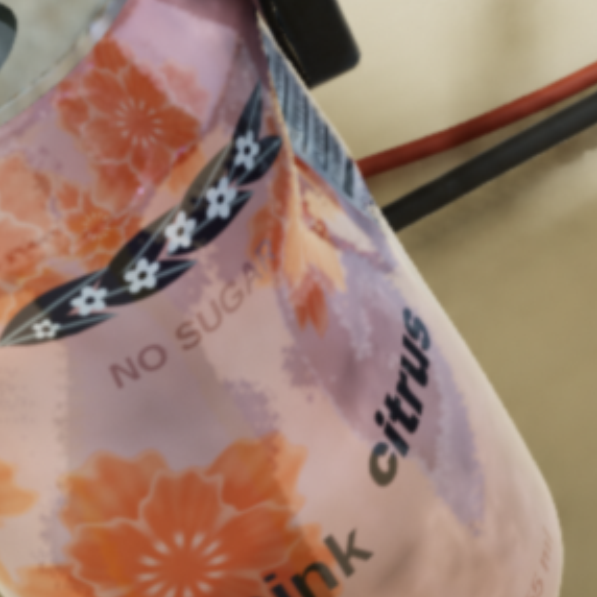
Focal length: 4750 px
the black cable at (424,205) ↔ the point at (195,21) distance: 17.5 cm
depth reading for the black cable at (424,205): 67.2 cm
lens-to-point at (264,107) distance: 50.8 cm
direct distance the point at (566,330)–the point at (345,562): 13.3 cm
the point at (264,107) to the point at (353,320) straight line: 3.3 cm
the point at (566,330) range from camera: 65.7 cm
